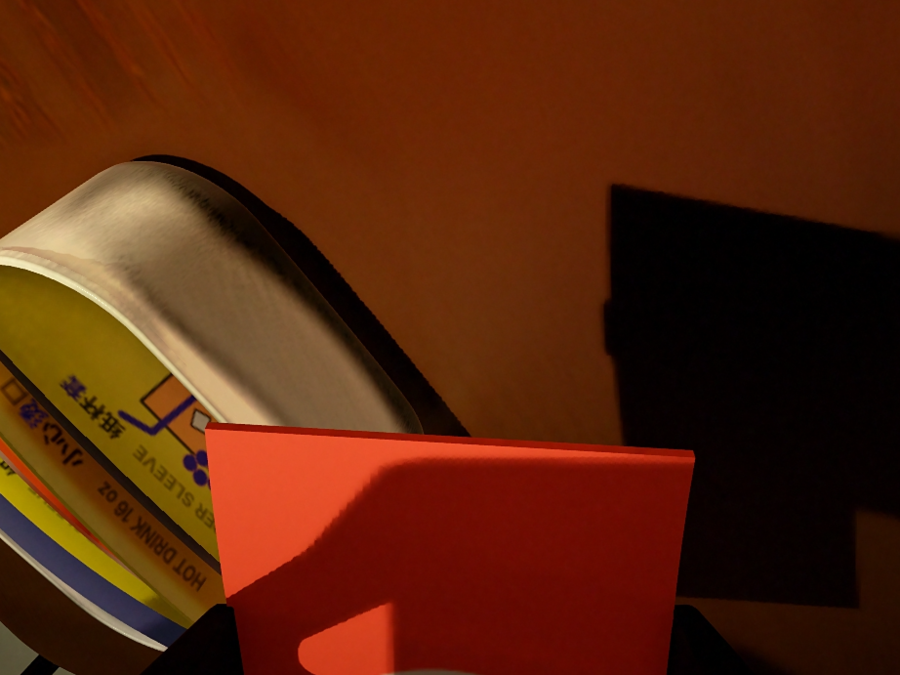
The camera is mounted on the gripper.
What advance is still needed to bring the fingertips level with the white dish at [195, 252] (mm)? 99
Is the white dish at [195, 252] positioned to the left or right of the gripper in this frame? left
